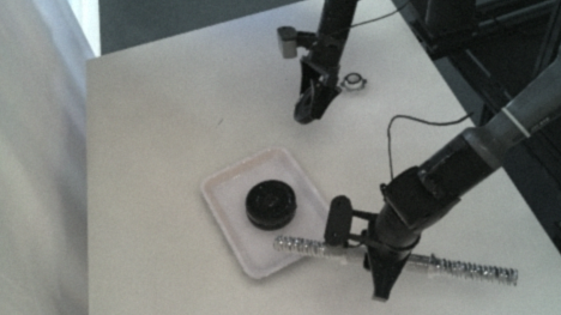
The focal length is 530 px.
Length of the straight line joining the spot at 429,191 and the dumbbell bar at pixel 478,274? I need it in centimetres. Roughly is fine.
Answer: 24cm
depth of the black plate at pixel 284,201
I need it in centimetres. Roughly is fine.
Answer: 97cm
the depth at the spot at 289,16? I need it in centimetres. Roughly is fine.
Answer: 140cm
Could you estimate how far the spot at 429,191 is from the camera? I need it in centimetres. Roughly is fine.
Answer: 60cm
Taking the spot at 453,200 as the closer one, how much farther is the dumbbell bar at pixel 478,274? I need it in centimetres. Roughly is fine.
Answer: 17cm
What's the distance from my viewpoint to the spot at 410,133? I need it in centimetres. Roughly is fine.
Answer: 109cm
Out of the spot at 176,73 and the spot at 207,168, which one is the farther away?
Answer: the spot at 176,73
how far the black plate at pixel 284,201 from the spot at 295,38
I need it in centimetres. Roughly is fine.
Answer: 29cm
